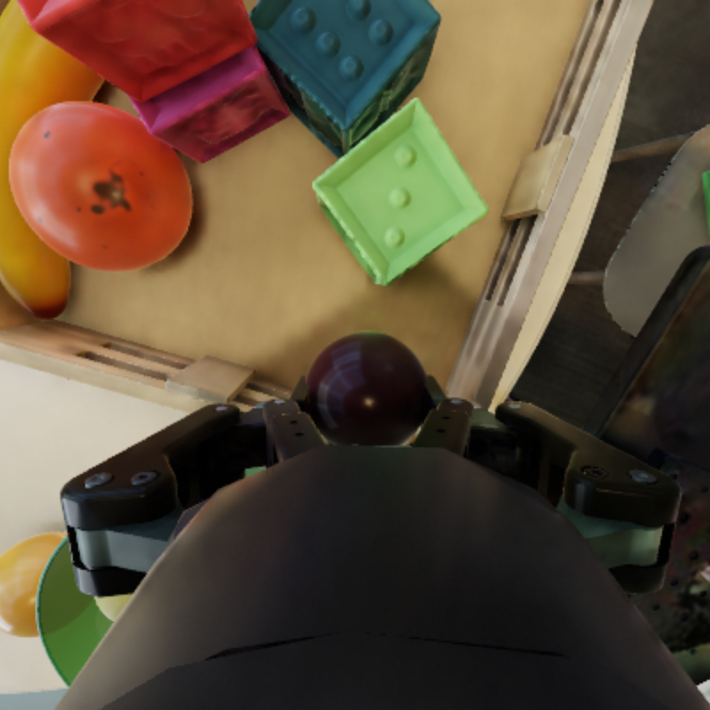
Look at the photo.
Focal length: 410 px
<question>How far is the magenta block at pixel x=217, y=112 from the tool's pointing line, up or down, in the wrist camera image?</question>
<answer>12 cm up.</answer>
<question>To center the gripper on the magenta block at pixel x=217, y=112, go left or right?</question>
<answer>My answer: left.</answer>
